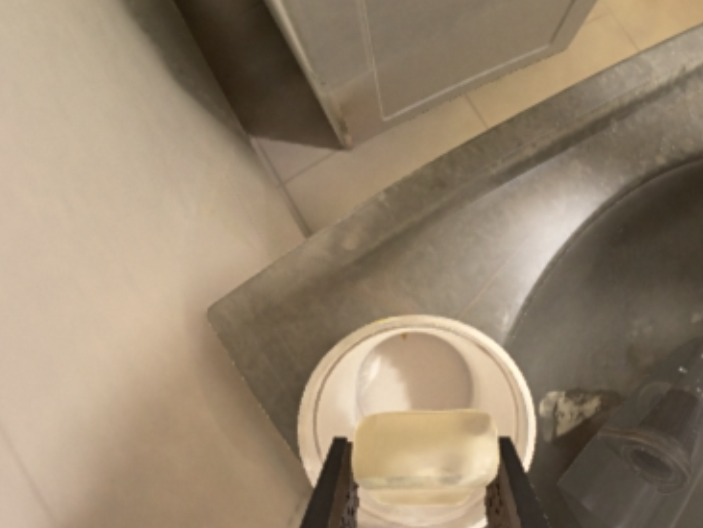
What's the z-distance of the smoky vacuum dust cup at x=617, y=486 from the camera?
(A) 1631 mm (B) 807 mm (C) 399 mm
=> (C) 399 mm
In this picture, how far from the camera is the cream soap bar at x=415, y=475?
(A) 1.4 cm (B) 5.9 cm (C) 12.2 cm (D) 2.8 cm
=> (C) 12.2 cm
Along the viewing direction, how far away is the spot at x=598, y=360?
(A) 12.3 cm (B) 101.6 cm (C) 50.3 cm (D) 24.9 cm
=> (C) 50.3 cm
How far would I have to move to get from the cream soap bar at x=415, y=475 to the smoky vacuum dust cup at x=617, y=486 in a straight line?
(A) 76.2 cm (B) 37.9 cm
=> (B) 37.9 cm
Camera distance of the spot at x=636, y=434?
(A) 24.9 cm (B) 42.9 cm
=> (B) 42.9 cm
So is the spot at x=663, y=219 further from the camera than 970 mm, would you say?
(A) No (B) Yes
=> (A) No
